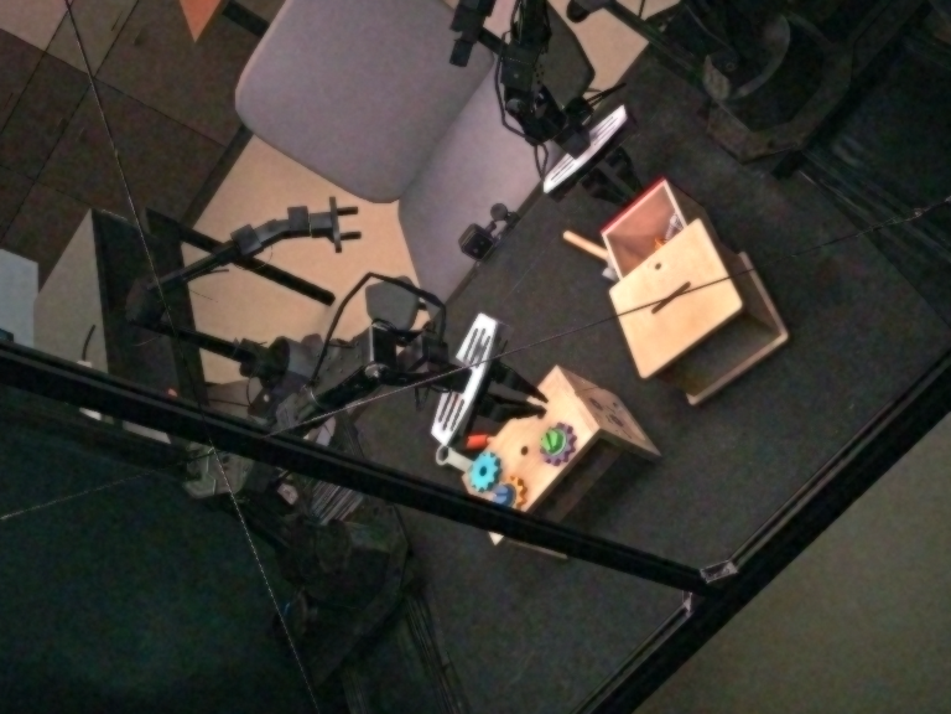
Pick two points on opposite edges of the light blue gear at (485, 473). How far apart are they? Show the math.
Actual span: about 5.4 cm
Endpoints: (479, 492), (492, 452)
Apparent span = sqrt((492 - 479)^2 + (492 - 452)^2) = 42 px
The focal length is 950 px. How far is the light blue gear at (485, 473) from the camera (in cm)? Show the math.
Depth = focal length * actual span / apparent span = 950 * 5.4 / 42 = 122.1 cm
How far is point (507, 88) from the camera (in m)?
1.20
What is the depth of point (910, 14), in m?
1.11
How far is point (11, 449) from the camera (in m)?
1.43
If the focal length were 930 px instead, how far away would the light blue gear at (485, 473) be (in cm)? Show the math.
Depth = focal length * actual span / apparent span = 930 * 5.4 / 42 = 119.6 cm
